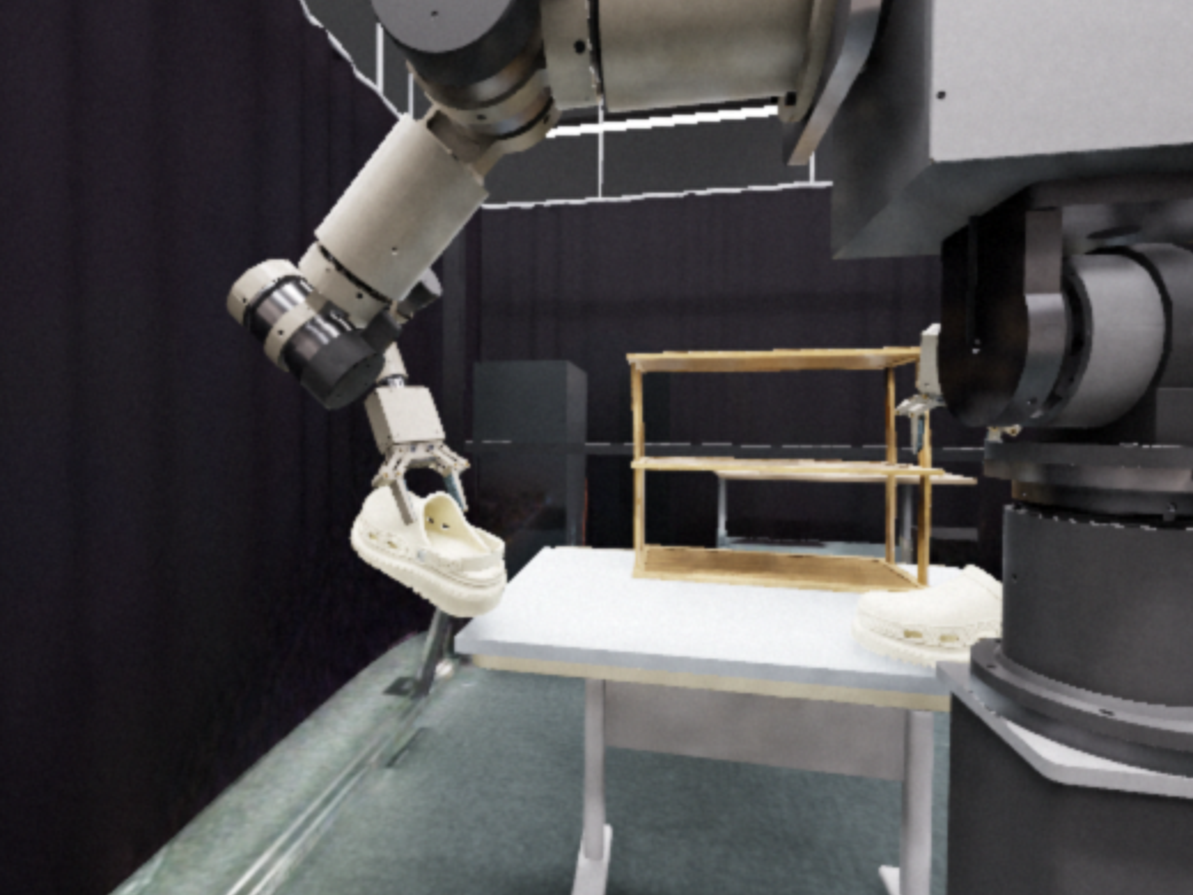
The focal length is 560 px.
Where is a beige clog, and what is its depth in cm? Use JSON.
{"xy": [469, 584], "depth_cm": 65.7}
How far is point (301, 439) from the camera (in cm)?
160.1
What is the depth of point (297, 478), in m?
1.577
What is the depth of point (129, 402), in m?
1.057
